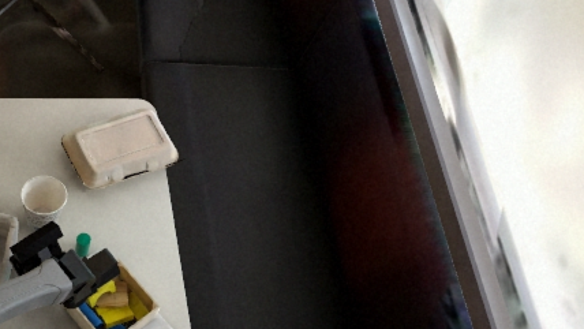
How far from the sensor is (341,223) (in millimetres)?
2037

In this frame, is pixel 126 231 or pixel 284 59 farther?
pixel 284 59

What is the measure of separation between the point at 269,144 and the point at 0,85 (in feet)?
3.359

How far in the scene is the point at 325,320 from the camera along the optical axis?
1958 millimetres

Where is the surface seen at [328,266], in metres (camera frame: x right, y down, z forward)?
(0.097, 0.276, 2.046)

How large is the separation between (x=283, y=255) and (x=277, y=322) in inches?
7.50

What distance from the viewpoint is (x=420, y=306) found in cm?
170.6

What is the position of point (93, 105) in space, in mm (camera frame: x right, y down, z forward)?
(-463, -137, 1772)

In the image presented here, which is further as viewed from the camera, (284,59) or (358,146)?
(284,59)

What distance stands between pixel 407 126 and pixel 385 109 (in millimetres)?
68

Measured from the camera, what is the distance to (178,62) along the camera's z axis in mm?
2254

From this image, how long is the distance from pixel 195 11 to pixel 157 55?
225 millimetres

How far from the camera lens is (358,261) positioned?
1949 millimetres

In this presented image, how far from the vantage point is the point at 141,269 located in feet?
5.247

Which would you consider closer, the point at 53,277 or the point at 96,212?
the point at 53,277

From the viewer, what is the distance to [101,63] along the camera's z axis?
275.7 centimetres

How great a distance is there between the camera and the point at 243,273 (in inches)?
77.13
